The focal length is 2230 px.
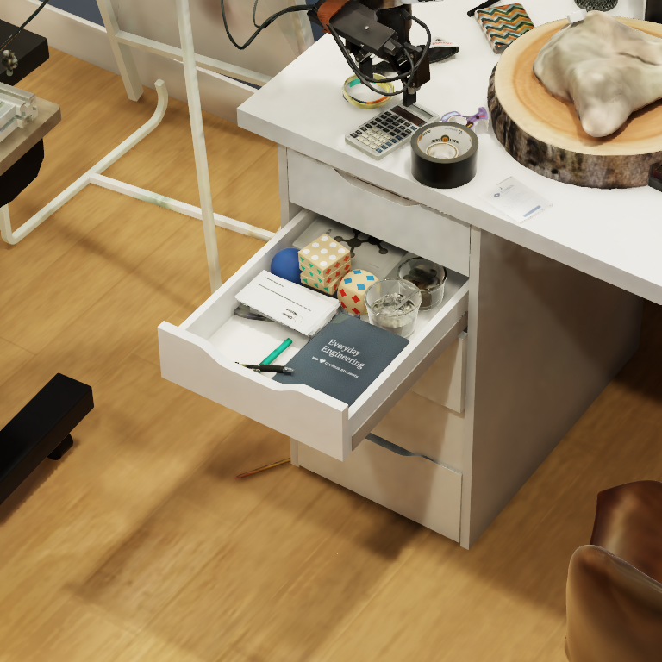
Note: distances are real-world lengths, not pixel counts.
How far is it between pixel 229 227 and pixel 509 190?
1204 millimetres

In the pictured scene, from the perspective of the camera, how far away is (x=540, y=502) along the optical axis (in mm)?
3774

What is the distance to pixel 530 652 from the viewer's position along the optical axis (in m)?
3.534

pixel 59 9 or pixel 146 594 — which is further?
pixel 59 9

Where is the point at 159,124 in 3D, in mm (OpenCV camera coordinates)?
(-351, -423, 4574)

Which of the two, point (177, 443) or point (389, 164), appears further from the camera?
point (177, 443)

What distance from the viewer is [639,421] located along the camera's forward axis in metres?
3.912

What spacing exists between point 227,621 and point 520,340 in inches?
25.65

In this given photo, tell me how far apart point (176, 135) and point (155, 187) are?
0.171 m

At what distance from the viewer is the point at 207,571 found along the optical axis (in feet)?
12.047

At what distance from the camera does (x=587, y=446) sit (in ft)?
12.693

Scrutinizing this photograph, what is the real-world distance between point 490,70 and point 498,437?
23.74 inches

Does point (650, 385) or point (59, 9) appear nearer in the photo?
point (650, 385)

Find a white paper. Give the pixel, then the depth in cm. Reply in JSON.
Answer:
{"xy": [296, 315], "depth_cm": 333.5}

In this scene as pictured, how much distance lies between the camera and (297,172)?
338.6cm

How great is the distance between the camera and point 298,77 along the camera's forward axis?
3.415 metres

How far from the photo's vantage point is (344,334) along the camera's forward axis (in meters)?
3.308

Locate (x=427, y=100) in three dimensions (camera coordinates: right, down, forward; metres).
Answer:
(0.146, -0.348, 3.366)
